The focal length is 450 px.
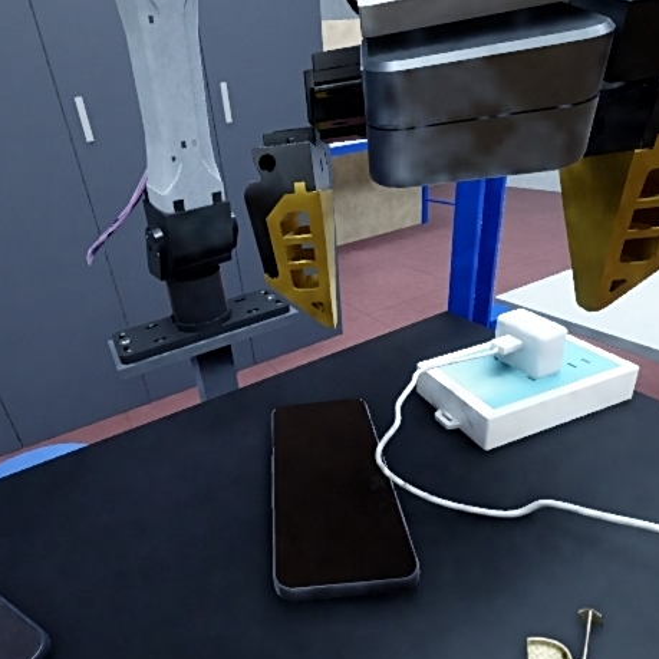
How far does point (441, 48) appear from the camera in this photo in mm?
81

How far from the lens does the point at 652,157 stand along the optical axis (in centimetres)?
14.3

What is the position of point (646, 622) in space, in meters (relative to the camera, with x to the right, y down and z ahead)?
(0.140, 0.132, 0.220)

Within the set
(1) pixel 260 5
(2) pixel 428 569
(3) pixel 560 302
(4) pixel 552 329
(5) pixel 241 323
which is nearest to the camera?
(2) pixel 428 569

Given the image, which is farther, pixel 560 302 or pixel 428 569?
pixel 560 302

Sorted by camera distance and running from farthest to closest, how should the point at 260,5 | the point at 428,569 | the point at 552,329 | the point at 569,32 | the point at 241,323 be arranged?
the point at 260,5 → the point at 241,323 → the point at 552,329 → the point at 428,569 → the point at 569,32

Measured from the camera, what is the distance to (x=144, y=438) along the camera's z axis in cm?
34.8

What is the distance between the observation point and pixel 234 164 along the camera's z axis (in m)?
1.54

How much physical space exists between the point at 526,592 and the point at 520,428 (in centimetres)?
11.4

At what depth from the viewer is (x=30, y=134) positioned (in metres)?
1.19

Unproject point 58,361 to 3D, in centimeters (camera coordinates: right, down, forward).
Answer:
(-93.9, 10.8, 144.2)

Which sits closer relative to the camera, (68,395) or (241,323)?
(241,323)

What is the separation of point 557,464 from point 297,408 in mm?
180

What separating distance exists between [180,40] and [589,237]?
0.33 meters

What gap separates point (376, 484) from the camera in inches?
11.12

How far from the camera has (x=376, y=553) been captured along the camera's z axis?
241 millimetres

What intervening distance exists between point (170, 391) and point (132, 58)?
1.52m

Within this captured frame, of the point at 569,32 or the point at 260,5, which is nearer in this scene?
the point at 569,32

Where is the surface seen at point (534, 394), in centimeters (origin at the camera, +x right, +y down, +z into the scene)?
(13.8, 4.5, 32.7)

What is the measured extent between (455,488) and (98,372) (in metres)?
1.54

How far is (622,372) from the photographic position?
34.5 cm

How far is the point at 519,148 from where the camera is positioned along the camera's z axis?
0.285 ft

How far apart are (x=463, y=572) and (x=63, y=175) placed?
4.835ft
